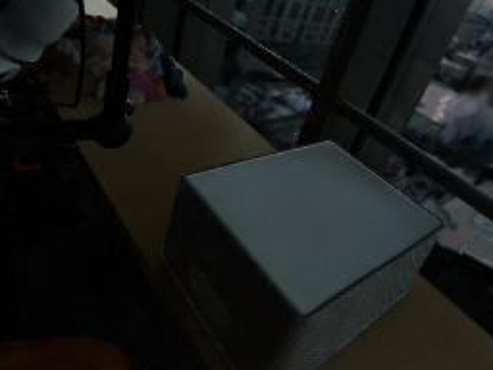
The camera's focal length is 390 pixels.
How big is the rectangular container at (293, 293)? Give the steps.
True size: about 38.9 cm
Edges: (196, 314), (373, 171)
Apparent size = sqrt((373 - 196)^2 + (314 - 171)^2) = 228 px
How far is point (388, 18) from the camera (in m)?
0.87
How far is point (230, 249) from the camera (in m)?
0.49
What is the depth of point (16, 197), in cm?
64.3
